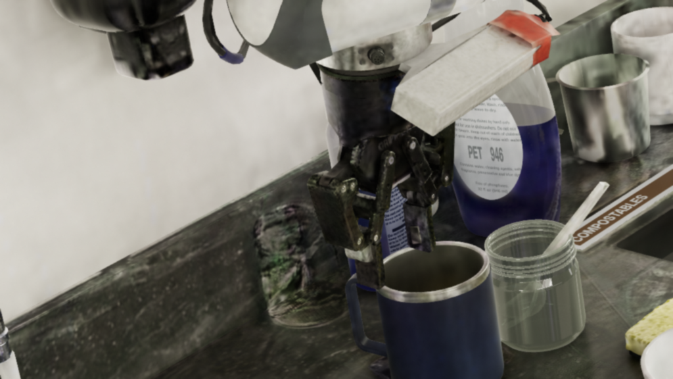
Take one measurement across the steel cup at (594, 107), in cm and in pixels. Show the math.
Real size: about 7.8 cm
Opposite edges: (564, 108), (649, 107)
Apparent size = sqrt((649 - 564)^2 + (108 - 107)^2) = 85 px
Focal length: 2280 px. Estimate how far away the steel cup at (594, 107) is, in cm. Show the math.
Distance = focal length * real size / apparent size = 2280 * 7.8 / 85 = 209.2 cm
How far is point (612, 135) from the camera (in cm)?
208.6
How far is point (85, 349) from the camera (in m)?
1.806
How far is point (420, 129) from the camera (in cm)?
163.9
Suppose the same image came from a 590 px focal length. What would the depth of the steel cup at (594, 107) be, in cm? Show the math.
Distance = focal length * real size / apparent size = 590 * 7.8 / 85 = 54.1 cm
